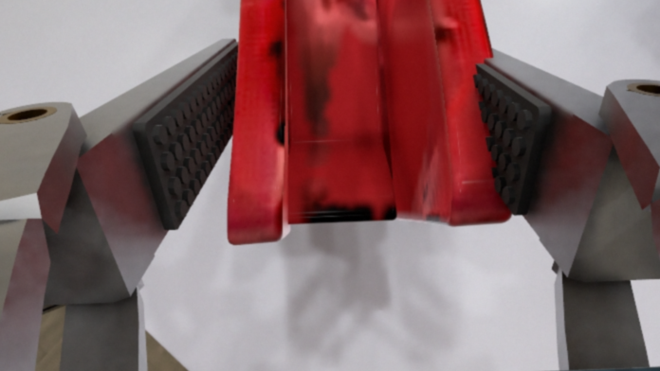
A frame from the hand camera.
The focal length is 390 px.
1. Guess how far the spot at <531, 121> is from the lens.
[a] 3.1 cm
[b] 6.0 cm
b
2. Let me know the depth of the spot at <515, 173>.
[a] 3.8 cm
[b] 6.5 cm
b
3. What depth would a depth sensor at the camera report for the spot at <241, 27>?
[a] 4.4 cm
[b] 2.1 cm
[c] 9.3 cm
c
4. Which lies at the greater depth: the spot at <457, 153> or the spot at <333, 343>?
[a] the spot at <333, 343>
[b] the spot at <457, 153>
a
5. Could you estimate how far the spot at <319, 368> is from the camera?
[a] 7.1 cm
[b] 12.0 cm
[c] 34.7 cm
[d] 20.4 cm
d
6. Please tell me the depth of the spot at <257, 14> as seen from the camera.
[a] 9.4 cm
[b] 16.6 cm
a
